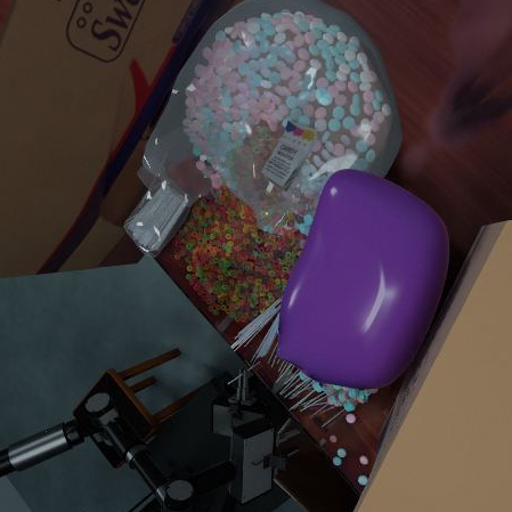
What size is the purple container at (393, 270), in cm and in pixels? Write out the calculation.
Real size ≈ 34.9 cm
Edge pixels: (328, 384), (402, 188)
Apparent size = √((402 − 328)² + (384 − 188)²) = 210 px
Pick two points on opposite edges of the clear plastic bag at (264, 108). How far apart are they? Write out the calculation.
Real size ≈ 49.4 cm
Edge pixels: (181, 70), (391, 166)
Apparent size = √((391 − 181)² + (166 − 70)²) = 231 px
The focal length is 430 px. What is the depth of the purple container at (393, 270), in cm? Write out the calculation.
Depth = focal length × real size ÷ apparent size = 430 × 34.9 ÷ 210 = 71.5 cm
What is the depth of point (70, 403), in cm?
238.4
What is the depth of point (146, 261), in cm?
205.7
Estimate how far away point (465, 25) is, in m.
0.883
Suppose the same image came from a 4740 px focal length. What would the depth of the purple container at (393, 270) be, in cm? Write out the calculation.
Depth = focal length × real size ÷ apparent size = 4740 × 34.9 ÷ 210 = 787.7 cm
